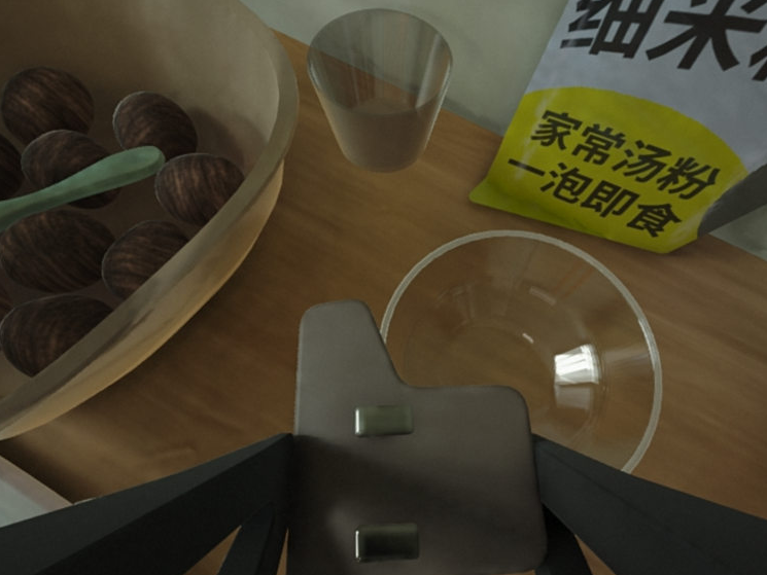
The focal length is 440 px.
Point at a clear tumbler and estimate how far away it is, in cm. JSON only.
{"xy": [393, 106], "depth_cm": 30.0}
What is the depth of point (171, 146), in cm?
25.0
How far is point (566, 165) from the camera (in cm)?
24.2
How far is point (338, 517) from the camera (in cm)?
8.6
